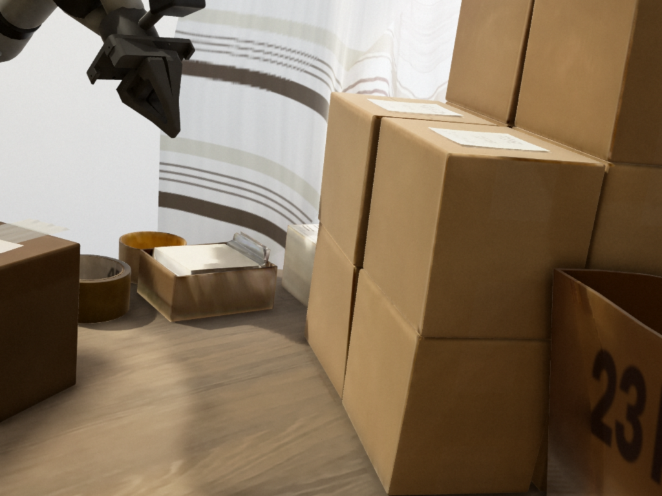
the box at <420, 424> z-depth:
61 cm.
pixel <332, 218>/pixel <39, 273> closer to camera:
Pixel <39, 273>.
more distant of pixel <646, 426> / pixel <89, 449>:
Pixel <89, 449>.
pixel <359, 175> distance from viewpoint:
72 cm.
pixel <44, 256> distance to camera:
67 cm.
